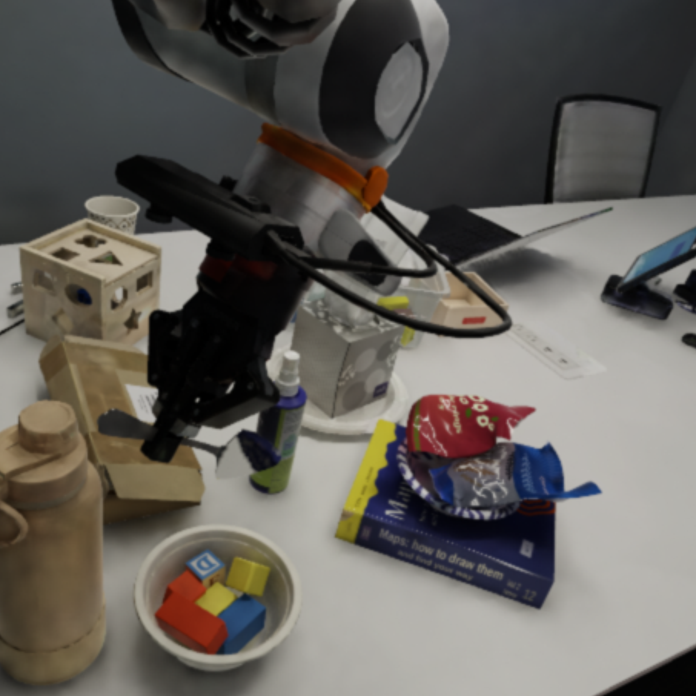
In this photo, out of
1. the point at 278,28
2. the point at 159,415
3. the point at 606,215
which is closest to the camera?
the point at 278,28

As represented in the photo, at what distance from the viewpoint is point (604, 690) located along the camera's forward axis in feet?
2.245

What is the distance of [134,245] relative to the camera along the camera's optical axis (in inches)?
39.92

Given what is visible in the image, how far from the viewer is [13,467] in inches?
17.82

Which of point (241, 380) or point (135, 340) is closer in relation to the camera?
point (241, 380)

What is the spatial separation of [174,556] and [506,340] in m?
0.808

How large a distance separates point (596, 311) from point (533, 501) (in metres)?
0.745

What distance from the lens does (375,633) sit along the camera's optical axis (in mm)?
682

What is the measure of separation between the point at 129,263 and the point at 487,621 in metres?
0.669

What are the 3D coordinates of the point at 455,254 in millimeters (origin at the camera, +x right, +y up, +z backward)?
(240, 209, -1551)

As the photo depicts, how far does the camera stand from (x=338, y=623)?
684mm

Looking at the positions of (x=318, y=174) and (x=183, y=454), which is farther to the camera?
(x=183, y=454)

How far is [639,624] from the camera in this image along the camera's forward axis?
76.5 cm

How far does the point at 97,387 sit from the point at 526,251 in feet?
3.890

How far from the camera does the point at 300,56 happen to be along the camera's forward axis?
13.67 inches

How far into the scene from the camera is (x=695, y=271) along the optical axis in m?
1.598

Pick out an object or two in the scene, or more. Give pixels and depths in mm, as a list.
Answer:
- wooden shape sorter box (111, 317): 943 mm
- tablet (675, 251): 1421 mm
- long red block (185, 613): 587 mm
- chair (575, 168): 2160 mm
- metal utensil (237, 464): 560 mm
- tan water bottle (39, 615): 515 mm

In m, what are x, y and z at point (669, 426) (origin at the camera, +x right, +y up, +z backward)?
(0.525, -0.130, -1.135)
